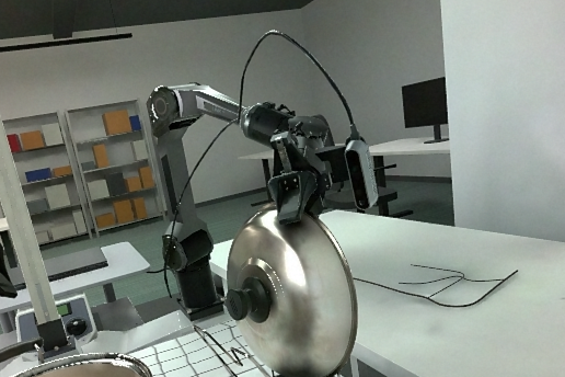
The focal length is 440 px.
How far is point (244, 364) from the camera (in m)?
0.702
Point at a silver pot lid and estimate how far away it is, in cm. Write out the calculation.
Location: (292, 317)
Opposite edges: (228, 292), (355, 292)
Apparent span = 355 − 228 = 127 px
True span ≈ 13.7 cm
Distance from the camera = focal length × true span ÷ apparent span = 440 × 13.7 ÷ 127 = 47.5 cm
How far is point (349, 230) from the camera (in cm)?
135.7
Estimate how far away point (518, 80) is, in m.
1.002
